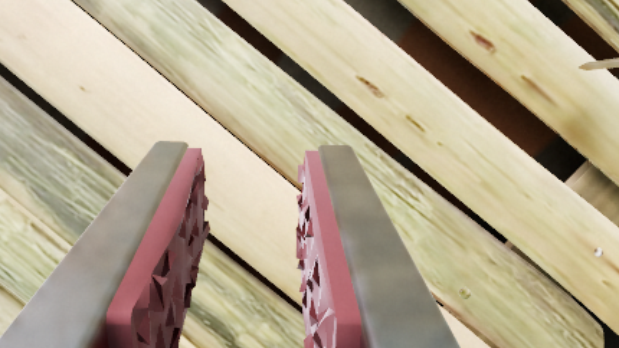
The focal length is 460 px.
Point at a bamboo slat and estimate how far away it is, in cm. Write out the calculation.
Position in the image: (599, 117)
Edge pixels: (501, 87), (555, 25)
Span in the image = sqrt((555 - 501)^2 + (87 - 25)^2) = 82 px
Actual span: about 2.7 cm
Distance from the camera = focal length * actual span / span in the image = 460 * 2.7 / 82 = 15.1 cm
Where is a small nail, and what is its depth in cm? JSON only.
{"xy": [585, 66], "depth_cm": 8.8}
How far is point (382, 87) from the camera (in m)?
0.151
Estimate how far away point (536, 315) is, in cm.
16.6
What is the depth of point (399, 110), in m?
0.152
